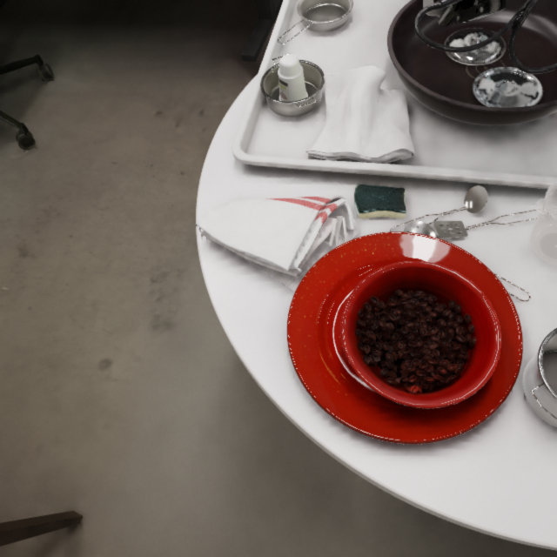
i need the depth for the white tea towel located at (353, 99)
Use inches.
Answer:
About 26.7 inches.
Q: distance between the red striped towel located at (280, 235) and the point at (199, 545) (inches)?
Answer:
Straight line: 35.0 inches.
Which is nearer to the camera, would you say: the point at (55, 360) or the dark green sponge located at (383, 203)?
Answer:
The closer one is the dark green sponge located at (383, 203).
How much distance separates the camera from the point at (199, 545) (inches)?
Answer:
44.9 inches, roughly.
